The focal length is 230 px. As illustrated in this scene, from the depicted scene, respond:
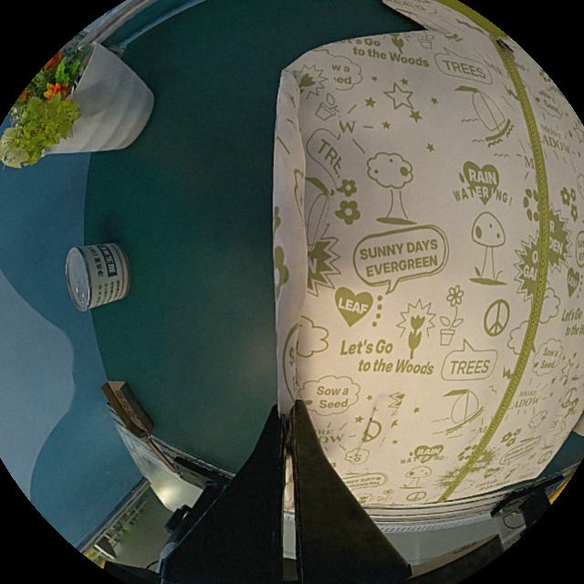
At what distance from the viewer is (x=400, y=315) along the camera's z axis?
0.15 metres

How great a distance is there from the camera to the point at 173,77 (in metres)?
0.16

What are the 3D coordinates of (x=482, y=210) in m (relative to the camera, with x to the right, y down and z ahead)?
(0.134, -0.058, 0.117)

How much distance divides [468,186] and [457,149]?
0.094ft

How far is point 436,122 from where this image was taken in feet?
0.36

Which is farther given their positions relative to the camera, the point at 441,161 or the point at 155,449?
the point at 155,449

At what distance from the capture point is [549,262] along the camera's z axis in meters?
0.10

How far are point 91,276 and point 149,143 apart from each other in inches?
6.28

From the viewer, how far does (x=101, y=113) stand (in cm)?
11.8

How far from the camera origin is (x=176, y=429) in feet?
0.91

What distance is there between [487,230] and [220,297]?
0.738 feet

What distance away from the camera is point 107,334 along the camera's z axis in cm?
27.7

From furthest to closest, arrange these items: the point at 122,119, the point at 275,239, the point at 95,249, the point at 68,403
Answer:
the point at 68,403 > the point at 95,249 > the point at 122,119 > the point at 275,239

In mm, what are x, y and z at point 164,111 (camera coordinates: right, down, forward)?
(-143, -203, 176)

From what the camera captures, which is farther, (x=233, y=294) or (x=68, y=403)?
(x=68, y=403)

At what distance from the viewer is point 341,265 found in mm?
148

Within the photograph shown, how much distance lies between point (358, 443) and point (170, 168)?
1.067ft
